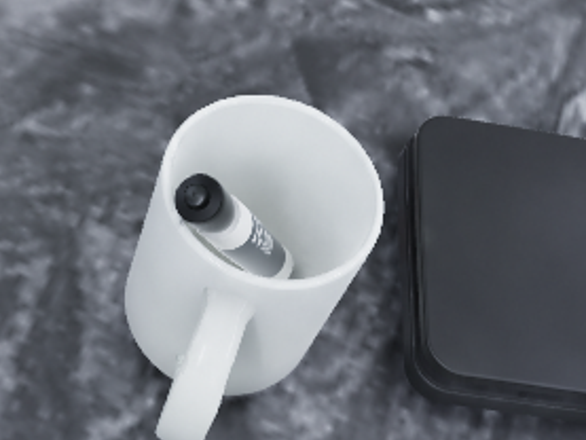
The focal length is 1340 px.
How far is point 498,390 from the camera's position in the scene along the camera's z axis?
553mm

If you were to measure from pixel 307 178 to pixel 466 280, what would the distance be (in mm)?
84

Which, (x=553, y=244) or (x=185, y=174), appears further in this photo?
(x=553, y=244)

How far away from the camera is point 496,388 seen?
55.4 cm

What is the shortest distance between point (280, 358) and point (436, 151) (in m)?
0.13

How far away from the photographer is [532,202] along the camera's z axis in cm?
59.2

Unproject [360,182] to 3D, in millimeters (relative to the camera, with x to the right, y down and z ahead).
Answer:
(25, -14, 500)

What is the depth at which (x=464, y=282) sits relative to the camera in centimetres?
56.2

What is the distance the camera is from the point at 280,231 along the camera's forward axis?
56.2cm

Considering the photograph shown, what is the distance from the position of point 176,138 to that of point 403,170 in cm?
15.6

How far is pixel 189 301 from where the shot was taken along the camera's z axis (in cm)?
48.4

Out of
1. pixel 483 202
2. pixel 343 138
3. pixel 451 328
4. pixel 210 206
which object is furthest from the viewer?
pixel 483 202

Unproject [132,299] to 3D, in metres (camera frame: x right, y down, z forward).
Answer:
(-0.064, 0.032, 0.530)

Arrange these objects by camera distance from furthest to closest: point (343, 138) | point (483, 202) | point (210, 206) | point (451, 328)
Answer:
point (483, 202), point (451, 328), point (343, 138), point (210, 206)

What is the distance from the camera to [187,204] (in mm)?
448

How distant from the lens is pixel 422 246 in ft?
1.86

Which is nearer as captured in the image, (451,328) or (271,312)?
(271,312)

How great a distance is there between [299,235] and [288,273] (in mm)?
16

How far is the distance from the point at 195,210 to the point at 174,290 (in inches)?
1.86

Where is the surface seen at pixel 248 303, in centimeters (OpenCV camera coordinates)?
(-1.5, 2.9, 46.8)

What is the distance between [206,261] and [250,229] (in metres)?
0.03

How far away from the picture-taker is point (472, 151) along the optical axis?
1.964ft
